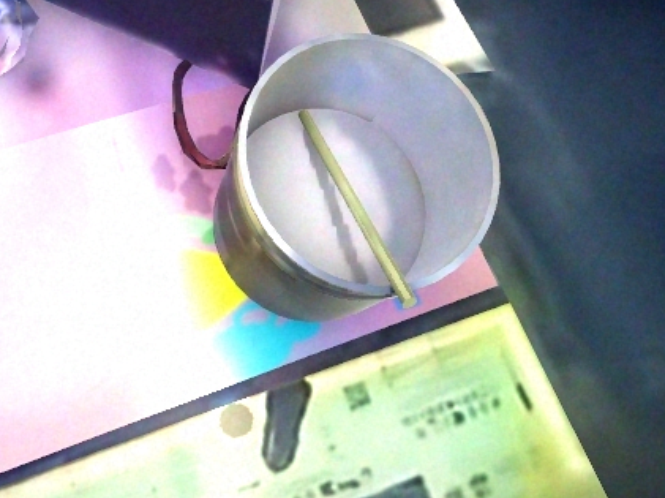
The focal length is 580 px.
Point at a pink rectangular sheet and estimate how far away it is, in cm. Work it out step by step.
Position in the image: (57, 291)
Edge pixels: (62, 133), (166, 409)
Span in the image = sqrt((166 - 62)**2 + (409 - 133)**2) = 295 px
Physical span ~ 18.3 cm
Depth = focal length * physical span / span in the image = 580 * 18.3 / 295 = 36.0 cm
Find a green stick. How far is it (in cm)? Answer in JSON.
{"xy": [313, 133], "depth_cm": 32.8}
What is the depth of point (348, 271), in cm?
32.5
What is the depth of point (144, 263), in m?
0.345
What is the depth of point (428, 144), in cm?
32.7
